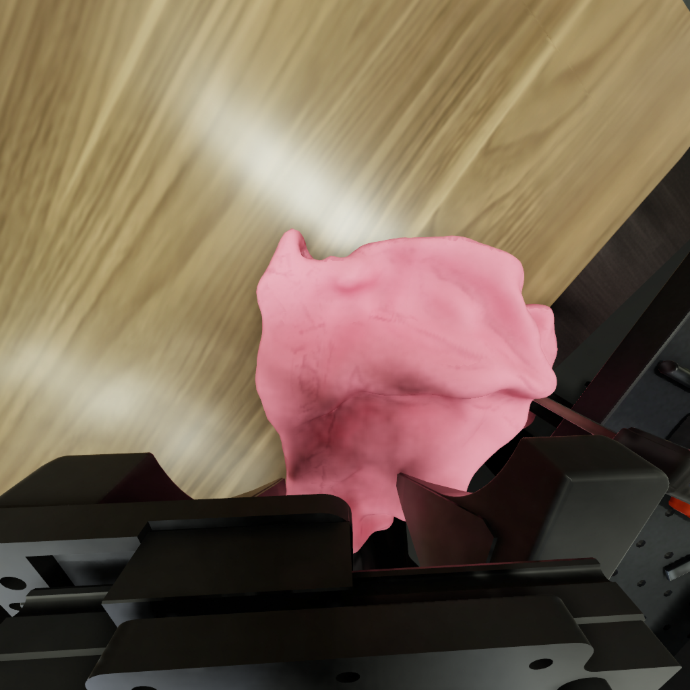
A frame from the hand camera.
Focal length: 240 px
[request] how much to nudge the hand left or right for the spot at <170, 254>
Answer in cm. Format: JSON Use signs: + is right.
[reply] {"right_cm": -10.2}
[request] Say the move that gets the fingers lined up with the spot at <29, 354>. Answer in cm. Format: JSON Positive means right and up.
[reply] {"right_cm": -19.9, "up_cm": 7.0}
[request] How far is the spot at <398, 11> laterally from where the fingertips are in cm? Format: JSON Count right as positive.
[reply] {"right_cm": 3.2}
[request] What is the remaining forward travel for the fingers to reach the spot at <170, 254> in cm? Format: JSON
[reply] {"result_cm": 5.1}
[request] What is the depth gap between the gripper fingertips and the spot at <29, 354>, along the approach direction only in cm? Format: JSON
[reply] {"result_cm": 4.2}
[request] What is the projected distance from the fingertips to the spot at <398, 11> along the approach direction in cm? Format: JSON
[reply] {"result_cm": 6.9}
